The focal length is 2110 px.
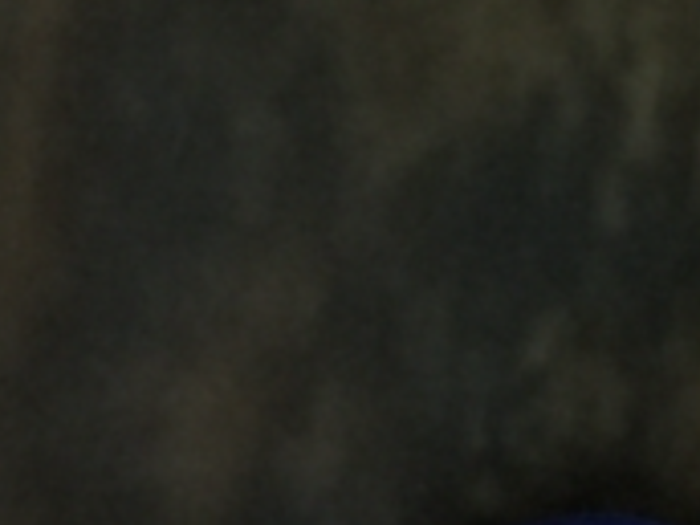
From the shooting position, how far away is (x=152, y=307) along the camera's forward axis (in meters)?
0.19

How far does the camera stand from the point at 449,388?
0.19m

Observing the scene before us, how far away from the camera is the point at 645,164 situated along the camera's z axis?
18.3 cm

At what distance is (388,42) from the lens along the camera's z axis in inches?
7.16

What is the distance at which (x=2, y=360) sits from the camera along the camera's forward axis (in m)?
0.19

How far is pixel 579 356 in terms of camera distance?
187 millimetres

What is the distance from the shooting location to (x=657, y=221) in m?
0.18

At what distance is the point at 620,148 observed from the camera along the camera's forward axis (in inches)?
7.19
